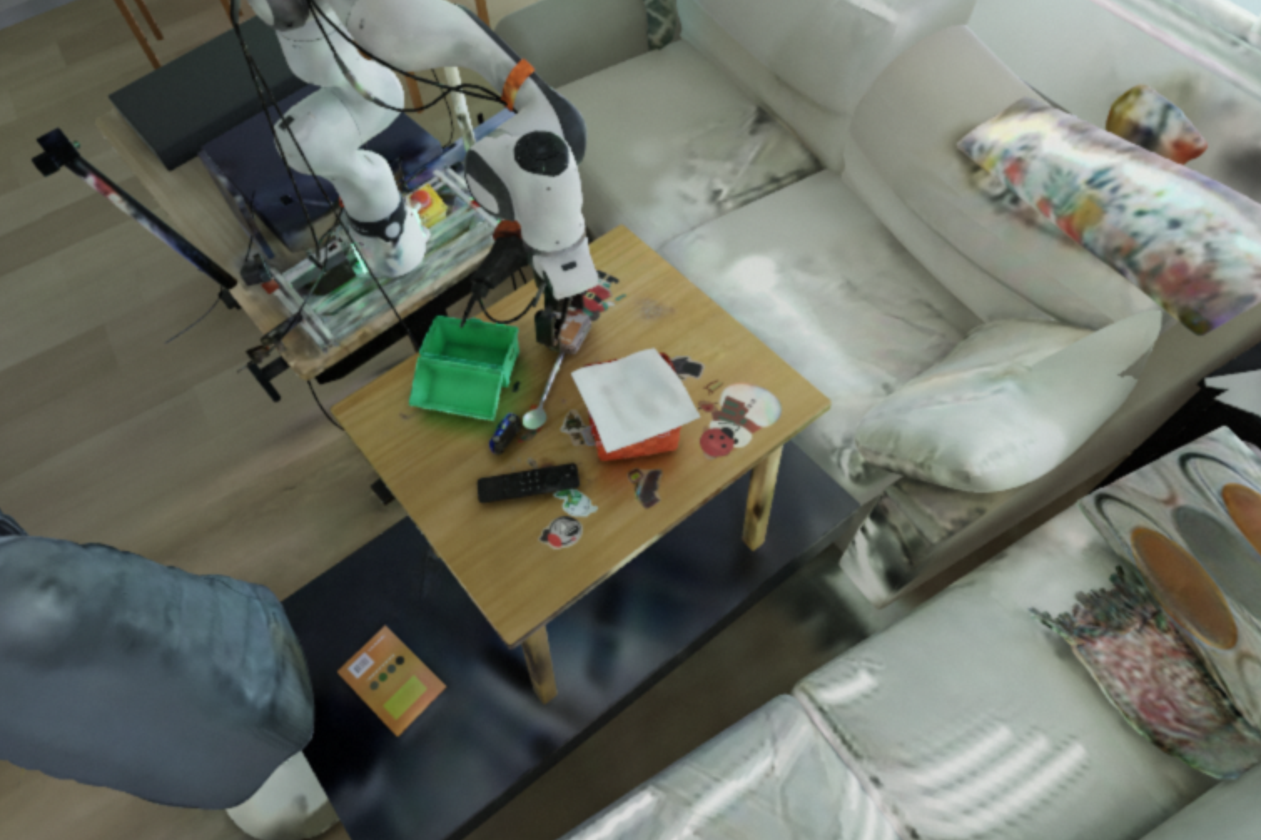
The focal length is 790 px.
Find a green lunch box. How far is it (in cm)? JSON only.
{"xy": [480, 376], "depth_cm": 123.5}
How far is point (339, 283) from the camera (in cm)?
175.2
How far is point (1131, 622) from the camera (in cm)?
147.2
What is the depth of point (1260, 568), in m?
1.343
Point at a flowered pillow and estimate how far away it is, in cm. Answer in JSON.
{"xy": [1059, 162], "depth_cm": 170.5}
